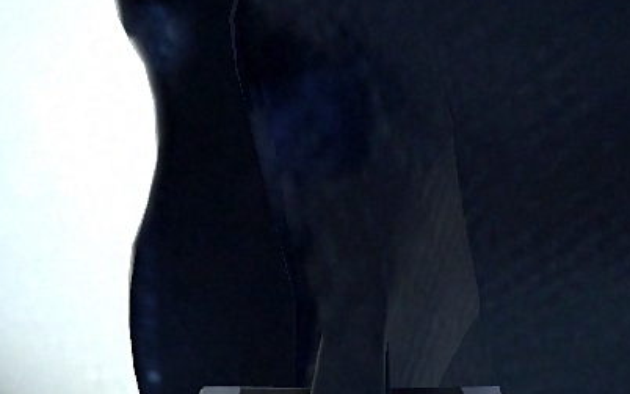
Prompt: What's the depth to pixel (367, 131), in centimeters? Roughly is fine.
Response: Approx. 16cm.

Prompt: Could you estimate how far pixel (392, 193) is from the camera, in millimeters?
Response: Approx. 161mm.

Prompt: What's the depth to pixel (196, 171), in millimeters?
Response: Approx. 214mm.

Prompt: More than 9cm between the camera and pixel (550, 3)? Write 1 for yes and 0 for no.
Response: 1

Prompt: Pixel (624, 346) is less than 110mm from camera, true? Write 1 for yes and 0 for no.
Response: 0

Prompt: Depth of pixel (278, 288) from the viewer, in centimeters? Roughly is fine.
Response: Approx. 22cm.

